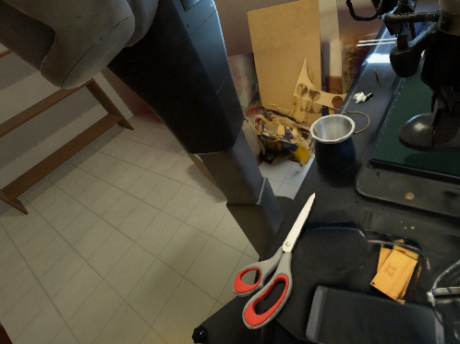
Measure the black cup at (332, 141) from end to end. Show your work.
Physical span ≈ 11.8 cm
Edge pixels: (331, 114), (335, 172)
Span in the image = √((335 − 331)² + (172 − 114)²) = 58 px
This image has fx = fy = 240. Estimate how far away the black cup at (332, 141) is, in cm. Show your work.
Distance = focal length × physical span / span in the image = 240 × 11.8 / 58 = 48.8 cm
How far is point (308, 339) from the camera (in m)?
0.323
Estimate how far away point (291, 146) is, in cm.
160.3
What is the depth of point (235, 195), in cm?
69.8
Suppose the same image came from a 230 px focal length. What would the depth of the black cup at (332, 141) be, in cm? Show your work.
Distance = focal length × physical span / span in the image = 230 × 11.8 / 58 = 46.8 cm
